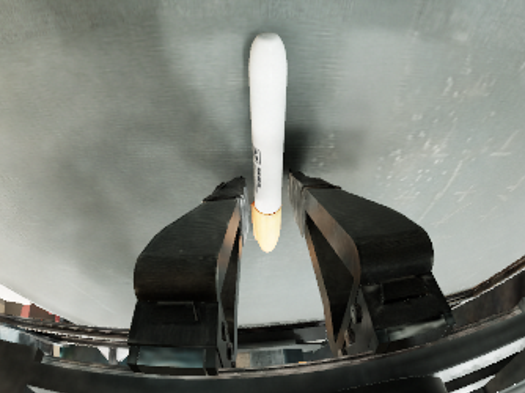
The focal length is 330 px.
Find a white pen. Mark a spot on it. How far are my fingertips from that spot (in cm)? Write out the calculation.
Where the fingertips would meet: pixel (267, 179), depth ~ 14.8 cm
White pen: pixel (271, 91), depth ~ 9.4 cm
Ahead = object depth - fingertip depth = 9.4 - 14.8 = -5.4 cm
Right of the fingertips ~ 0.0 cm
Down from the fingertips ~ -2.8 cm
Distance = sqrt(ahead**2 + right**2 + down**2) = sqrt((-5.4)**2 + 0.0**2 + (-2.8)**2) = 6.1 cm
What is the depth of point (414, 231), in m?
0.07
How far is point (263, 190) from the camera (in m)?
0.14
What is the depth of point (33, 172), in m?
0.13
